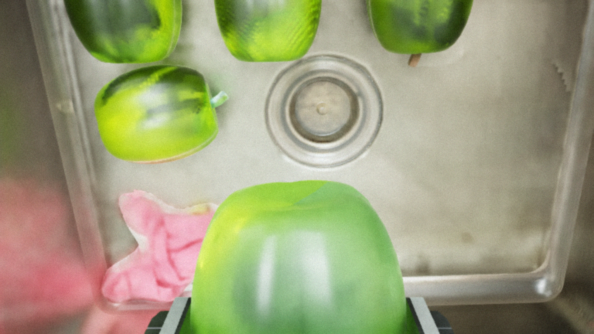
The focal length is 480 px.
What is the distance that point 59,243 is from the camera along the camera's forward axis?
0.441 meters

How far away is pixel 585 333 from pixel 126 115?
46.1cm

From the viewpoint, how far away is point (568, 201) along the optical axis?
18.92 inches

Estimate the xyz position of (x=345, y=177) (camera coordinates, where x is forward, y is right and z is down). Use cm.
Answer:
(49.1, 5.0, 1.1)

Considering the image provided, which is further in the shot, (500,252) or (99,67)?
(500,252)

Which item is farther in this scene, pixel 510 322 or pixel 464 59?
pixel 510 322

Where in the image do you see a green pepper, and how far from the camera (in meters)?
(165, 119), 0.385 meters

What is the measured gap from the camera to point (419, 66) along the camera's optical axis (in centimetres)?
44.9

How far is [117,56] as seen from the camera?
36.9 cm

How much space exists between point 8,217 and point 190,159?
0.167 metres

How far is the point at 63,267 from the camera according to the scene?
1.469 feet

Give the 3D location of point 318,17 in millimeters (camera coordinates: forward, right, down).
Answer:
(369, 16, -115)

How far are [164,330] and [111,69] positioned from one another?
1.121ft

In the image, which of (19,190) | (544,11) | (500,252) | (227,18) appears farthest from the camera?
(500,252)

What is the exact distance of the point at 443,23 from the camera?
35.3cm

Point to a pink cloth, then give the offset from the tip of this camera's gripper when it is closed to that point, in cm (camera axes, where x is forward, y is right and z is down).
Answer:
(155, 237), offset (30.1, -14.5, 1.5)

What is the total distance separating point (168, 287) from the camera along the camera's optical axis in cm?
50.1

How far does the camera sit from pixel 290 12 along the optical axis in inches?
13.74

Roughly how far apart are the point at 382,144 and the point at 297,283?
345 millimetres
